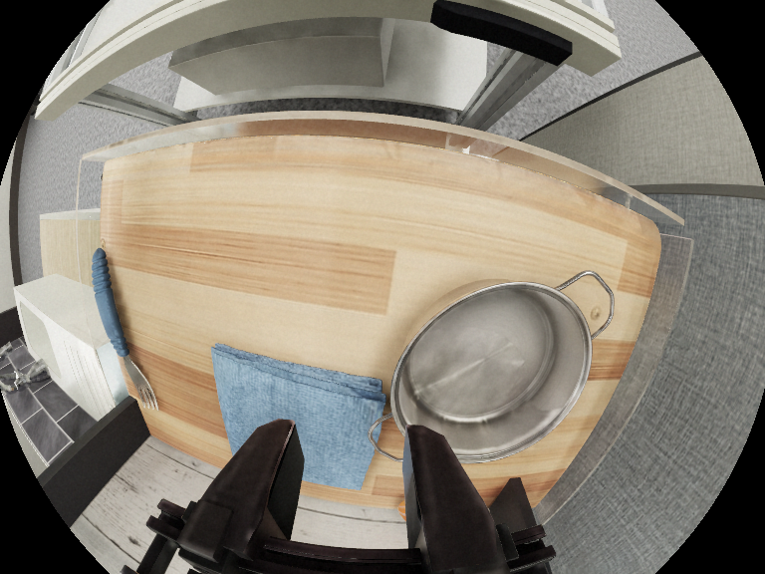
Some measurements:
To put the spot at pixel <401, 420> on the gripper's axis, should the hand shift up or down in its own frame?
Down.
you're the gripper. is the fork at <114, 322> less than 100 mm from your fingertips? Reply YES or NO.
NO.
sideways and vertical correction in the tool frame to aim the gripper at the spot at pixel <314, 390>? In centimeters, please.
Left by 2.7 cm and down by 1.9 cm.
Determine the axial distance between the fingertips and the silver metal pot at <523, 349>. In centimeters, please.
5.6 cm.
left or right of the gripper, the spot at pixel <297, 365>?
Left.
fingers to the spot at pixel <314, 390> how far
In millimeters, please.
64 mm.
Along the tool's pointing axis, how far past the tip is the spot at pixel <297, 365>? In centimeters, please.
6.0 cm.
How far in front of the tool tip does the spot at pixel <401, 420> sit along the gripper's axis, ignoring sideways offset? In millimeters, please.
32 mm.
